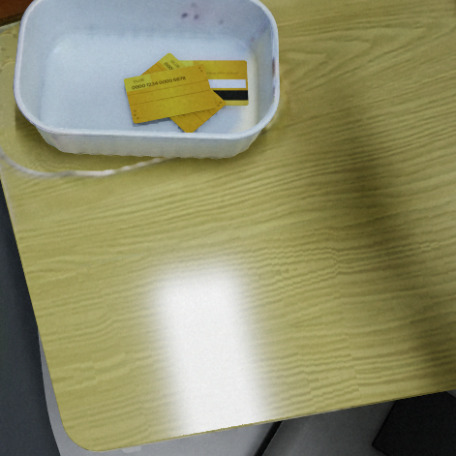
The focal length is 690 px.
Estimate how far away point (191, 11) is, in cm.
70.5
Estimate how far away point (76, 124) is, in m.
0.71
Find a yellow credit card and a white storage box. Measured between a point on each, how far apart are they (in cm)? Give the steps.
Yellow credit card: pixel (153, 96), depth ≈ 71.0 cm
White storage box: pixel (84, 72), depth ≈ 72.8 cm
Gap across the image ≈ 7.9 cm
Depth gap = 72.8 - 71.0 = 1.8 cm
Total distance = sqrt(gap across the image^2 + depth gap^2) = sqrt(7.9^2 + 1.8^2) = 8.1 cm
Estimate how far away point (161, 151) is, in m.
0.68
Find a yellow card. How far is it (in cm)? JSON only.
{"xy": [228, 81], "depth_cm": 72.1}
